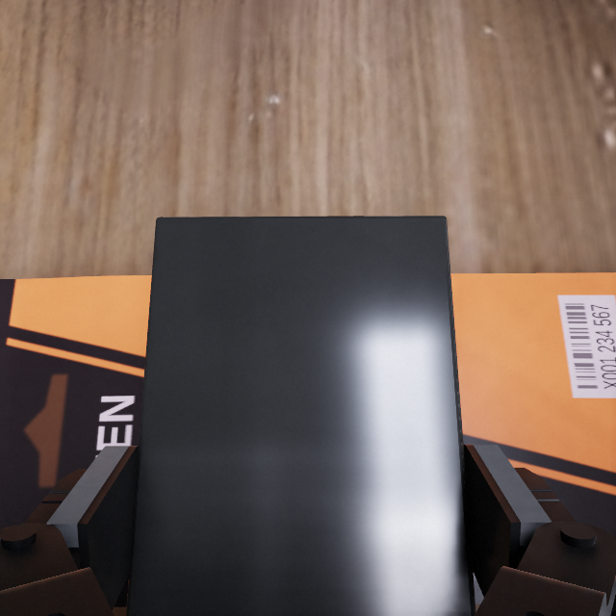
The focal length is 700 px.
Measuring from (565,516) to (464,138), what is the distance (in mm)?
145

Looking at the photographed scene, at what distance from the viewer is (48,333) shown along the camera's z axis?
20.7 cm

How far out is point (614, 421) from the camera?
19.6cm

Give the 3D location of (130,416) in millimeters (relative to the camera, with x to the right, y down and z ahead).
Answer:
(-50, 30, 197)

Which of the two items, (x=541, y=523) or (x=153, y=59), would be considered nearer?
(x=541, y=523)

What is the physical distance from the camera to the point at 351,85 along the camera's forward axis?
240 mm

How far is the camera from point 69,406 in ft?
0.652

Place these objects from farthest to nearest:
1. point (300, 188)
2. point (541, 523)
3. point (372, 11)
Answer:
point (372, 11), point (300, 188), point (541, 523)

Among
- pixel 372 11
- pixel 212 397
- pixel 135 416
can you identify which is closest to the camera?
pixel 212 397

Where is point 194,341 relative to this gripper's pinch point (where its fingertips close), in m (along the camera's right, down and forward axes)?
(-0.023, -0.031, 0.003)

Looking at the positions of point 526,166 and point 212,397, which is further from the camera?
point 526,166

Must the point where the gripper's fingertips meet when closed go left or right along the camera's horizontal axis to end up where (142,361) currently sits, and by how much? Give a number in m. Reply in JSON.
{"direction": "left", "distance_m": 0.046}

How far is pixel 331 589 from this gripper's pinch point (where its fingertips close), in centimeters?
2.2

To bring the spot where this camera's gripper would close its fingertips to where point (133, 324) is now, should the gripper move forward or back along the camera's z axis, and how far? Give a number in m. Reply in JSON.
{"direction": "forward", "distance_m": 0.056}

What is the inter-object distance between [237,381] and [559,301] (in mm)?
108

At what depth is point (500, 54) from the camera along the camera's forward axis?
24.5 cm

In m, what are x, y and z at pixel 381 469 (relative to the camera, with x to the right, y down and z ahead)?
(0.015, 0.033, 0.144)

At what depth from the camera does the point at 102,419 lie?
0.197 metres

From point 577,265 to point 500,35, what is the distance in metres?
0.089

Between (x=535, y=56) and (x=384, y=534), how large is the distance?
181 millimetres

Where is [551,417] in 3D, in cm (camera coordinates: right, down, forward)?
(6.8, 3.0, 19.5)

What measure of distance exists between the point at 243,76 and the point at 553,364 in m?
0.139

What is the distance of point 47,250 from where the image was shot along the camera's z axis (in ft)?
0.720

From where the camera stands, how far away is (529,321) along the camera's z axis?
0.206m

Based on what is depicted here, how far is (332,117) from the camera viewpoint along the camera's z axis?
236 millimetres

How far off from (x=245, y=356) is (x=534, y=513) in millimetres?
67

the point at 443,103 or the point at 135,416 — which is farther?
the point at 443,103
